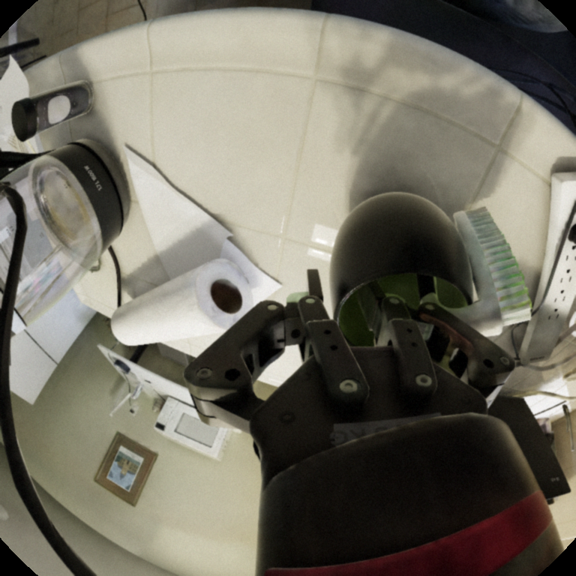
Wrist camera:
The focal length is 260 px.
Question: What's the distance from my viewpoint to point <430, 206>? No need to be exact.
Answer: approximately 0.15 metres

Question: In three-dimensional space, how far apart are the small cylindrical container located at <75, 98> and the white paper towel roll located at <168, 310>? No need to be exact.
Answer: approximately 0.27 metres

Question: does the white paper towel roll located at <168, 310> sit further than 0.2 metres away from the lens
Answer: yes

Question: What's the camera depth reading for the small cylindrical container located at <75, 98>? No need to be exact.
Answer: approximately 0.16 metres

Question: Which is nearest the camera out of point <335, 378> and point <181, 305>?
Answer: point <335, 378>

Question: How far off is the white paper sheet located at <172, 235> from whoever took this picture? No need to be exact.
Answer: approximately 0.29 metres

